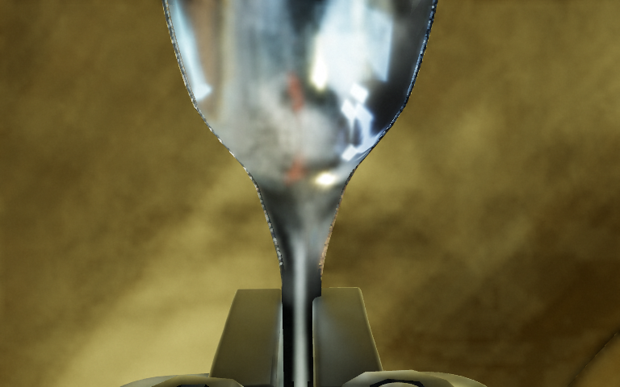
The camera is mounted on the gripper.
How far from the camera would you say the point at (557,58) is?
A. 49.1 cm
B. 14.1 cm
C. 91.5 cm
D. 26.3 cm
D. 26.3 cm
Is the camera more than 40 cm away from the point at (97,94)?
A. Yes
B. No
B. No
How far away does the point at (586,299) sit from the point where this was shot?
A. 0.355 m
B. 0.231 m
A. 0.355 m
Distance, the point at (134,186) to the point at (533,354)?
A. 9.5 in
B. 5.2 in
A. 9.5 in
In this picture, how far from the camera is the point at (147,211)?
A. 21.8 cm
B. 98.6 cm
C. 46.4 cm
A. 21.8 cm
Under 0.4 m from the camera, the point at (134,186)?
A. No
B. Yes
B. Yes
